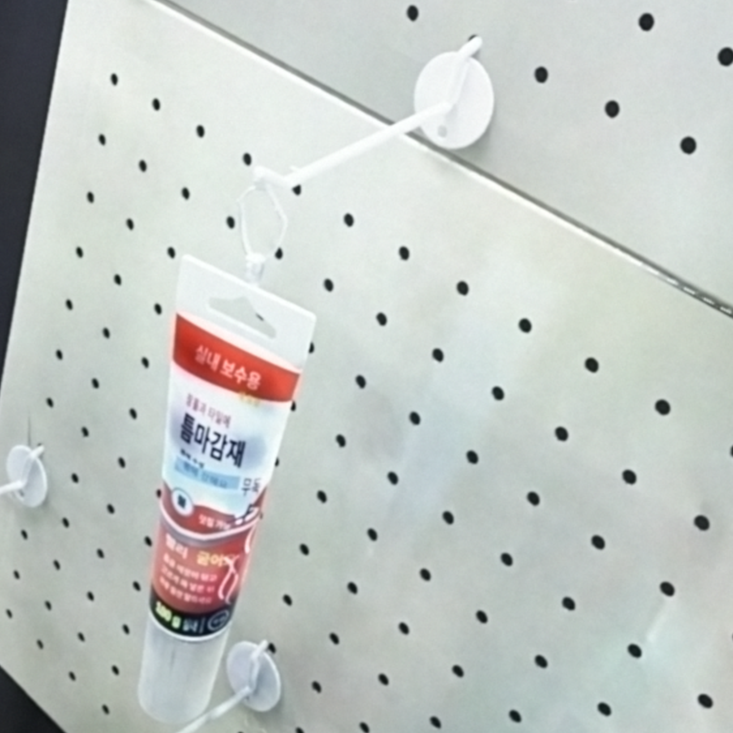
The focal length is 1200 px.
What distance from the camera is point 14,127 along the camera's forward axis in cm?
64.8

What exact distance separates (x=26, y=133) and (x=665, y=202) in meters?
0.385

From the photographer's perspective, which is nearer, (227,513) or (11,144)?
(227,513)

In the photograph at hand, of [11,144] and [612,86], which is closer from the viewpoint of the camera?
[612,86]

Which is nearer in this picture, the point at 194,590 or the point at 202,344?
the point at 202,344

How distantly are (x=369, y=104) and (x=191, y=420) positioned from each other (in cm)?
14.1

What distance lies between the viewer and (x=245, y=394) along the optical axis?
392 mm

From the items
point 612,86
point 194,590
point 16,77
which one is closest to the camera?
point 612,86

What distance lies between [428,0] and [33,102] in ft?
0.940

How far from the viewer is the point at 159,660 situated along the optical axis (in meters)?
0.462

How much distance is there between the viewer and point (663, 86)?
38.2cm

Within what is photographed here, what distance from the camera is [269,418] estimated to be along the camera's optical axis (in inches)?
15.49

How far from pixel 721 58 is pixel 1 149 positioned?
1.323ft

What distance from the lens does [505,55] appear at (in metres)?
0.415

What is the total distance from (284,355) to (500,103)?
0.393 feet

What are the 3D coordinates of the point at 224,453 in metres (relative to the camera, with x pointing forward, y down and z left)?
(0.402, 0.029, 0.048)

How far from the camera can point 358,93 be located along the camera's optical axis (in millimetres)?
458

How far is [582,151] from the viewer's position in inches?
15.92

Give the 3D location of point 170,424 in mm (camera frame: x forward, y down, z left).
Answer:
(414, 20, 68)

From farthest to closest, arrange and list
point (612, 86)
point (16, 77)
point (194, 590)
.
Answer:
point (16, 77) > point (194, 590) > point (612, 86)

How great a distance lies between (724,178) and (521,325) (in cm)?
13.2

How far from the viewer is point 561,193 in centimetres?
41.3

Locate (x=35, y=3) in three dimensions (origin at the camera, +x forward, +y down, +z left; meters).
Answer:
(0.617, -0.186, 0.170)
